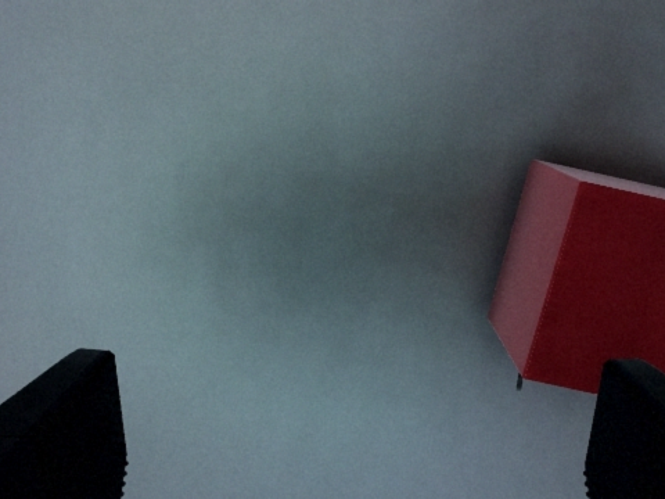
Question: Depth of the spot at pixel 498,15 from the viewer, in cm? Just the number.
Answer: 18.3

Question: What's the distance from my viewpoint to the spot at pixel 68,412, in cm? Just the number.
Answer: 9.8

Question: Give the 3D distance separating the spot at pixel 68,412 and the spot at pixel 498,15. In cm, please. Just the number.
Answer: 13.1

Question: Is the spot at pixel 572,304 more in the foreground than the spot at pixel 334,81? Yes or no?
Answer: yes

Question: What is the true 3D distance from the spot at pixel 334,81 to the spot at pixel 403,434, in cm? Just the number.
Answer: 9.0

Question: What distance is there between the spot at pixel 313,79 and the spot at pixel 572,304, in cm? Just the number.
Answer: 7.7

Question: Find the depth of the spot at pixel 403,434. In cm, please. Just the number.
Answer: 20.5

Question: Is the separation between the spot at pixel 76,132 and the camera under 10 centimetres? Yes or no?
Answer: no

